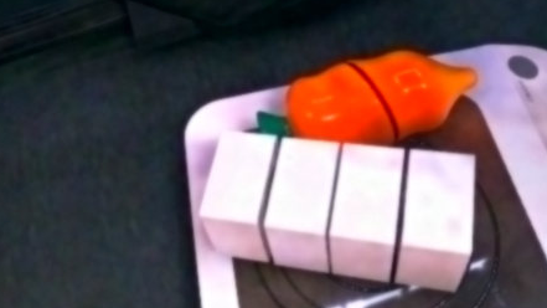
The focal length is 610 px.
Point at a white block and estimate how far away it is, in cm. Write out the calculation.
Location: (440, 184)
Opposite edges: (430, 287), (443, 151)
Apparent span = √((443 - 430)² + (287 - 151)²) = 137 px
True span ≈ 4.9 cm
Depth = focal length × true span / apparent span = 610 × 4.9 / 137 = 21.8 cm
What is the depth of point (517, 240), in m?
0.23
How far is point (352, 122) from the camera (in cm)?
23.1
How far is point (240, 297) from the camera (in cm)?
23.4
